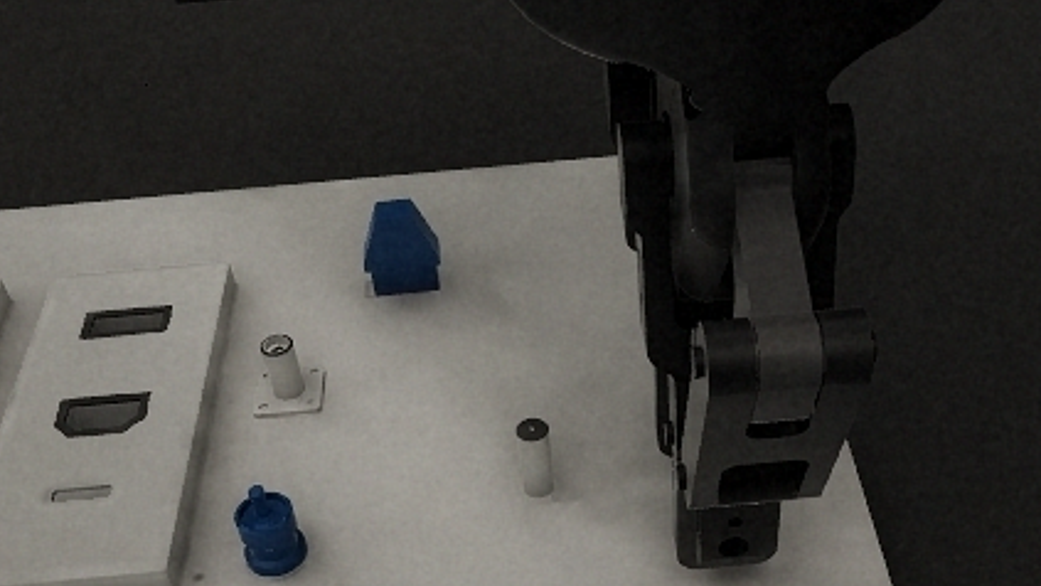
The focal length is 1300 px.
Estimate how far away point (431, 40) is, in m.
0.49
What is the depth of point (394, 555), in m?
0.30
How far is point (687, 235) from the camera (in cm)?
20.9
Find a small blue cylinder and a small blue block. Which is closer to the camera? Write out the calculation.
Small blue cylinder: at (257, 523), depth ≈ 29.2 cm
Small blue block: at (394, 244), depth ≈ 35.7 cm
Depths: 29.2 < 35.7
Closer to the camera: small blue cylinder
